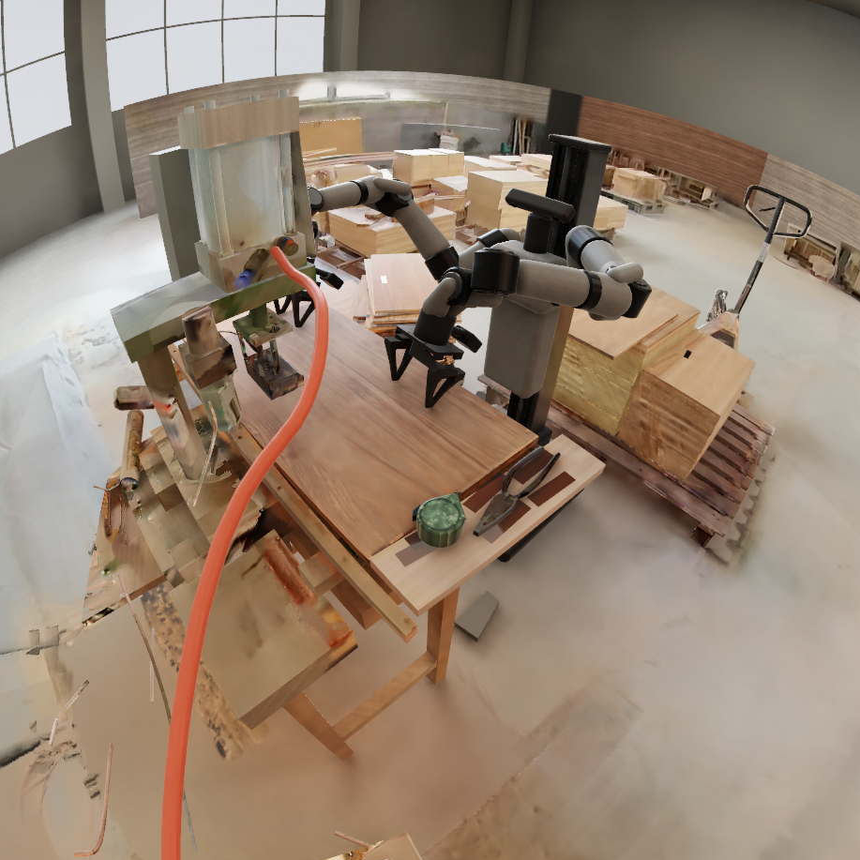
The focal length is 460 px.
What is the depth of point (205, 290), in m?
0.485
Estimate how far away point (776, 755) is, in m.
1.056
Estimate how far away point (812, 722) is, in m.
1.119
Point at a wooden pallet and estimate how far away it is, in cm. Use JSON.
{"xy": [752, 433], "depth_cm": 198.4}
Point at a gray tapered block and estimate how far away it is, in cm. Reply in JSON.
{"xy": [483, 611], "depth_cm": 134.6}
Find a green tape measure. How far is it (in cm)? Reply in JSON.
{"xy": [432, 520], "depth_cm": 53.8}
